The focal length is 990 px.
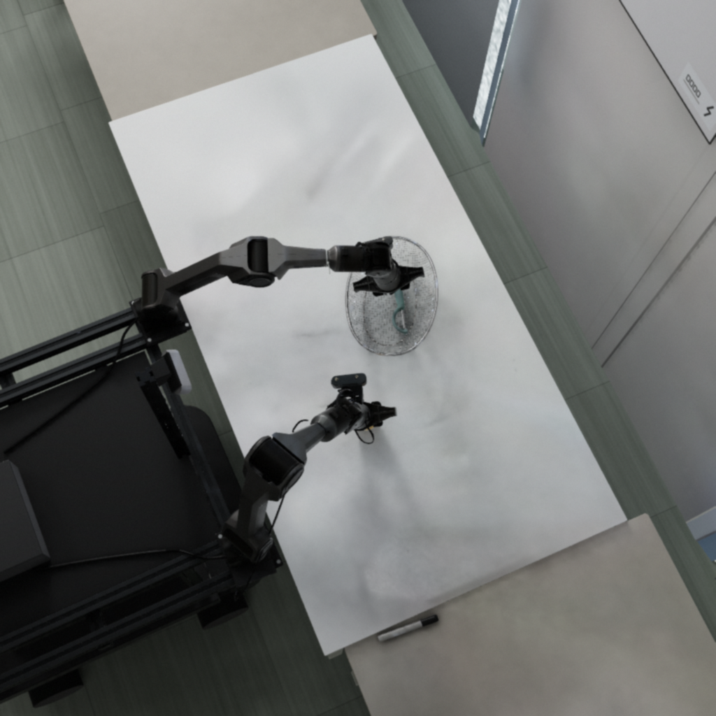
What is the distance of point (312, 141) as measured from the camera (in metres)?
2.553

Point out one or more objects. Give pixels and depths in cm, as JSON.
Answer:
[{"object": "silver wire mesh basket", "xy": [396, 354], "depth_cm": 228.5}]

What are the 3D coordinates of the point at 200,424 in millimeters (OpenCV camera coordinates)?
(-454, 190, 2856)

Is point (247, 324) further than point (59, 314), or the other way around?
point (59, 314)

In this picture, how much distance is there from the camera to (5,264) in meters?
3.222

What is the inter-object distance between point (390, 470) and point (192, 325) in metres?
0.584

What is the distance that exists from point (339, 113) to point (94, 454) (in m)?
1.069

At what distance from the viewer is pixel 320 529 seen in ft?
7.240

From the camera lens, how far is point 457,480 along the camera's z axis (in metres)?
2.256

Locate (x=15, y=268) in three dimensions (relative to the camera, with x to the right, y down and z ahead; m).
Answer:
(-1.111, -0.289, 3.218)

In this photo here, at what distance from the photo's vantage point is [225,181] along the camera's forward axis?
2504 millimetres

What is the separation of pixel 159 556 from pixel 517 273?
161.7cm

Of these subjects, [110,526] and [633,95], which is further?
[633,95]

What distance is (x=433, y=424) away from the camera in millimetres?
2300

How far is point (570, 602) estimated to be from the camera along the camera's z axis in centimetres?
218.1

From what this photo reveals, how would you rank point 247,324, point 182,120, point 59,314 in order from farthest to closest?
point 59,314 > point 182,120 > point 247,324

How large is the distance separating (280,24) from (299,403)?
1.085 meters

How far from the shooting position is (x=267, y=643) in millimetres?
2839
